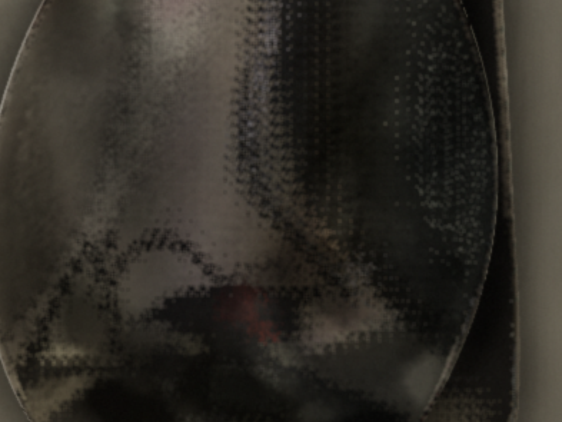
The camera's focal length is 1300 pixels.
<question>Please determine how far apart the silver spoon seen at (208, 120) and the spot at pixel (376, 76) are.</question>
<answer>about 0.5 inches</answer>
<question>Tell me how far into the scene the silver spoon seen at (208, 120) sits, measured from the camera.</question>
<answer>about 3.8 inches</answer>
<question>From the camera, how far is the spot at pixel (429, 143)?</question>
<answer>about 3.7 inches</answer>
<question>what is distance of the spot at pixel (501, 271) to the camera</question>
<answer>about 4.3 inches</answer>
